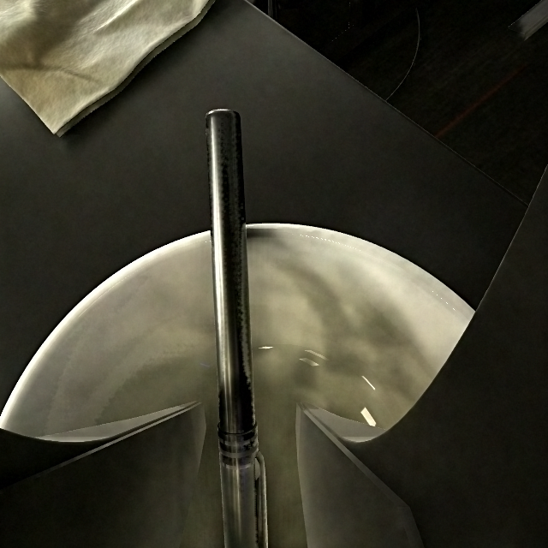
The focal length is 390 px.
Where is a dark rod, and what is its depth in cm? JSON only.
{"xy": [223, 175], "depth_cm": 9.4}
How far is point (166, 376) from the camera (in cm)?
13.6
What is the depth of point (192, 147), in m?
0.20
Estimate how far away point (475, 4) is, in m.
1.12
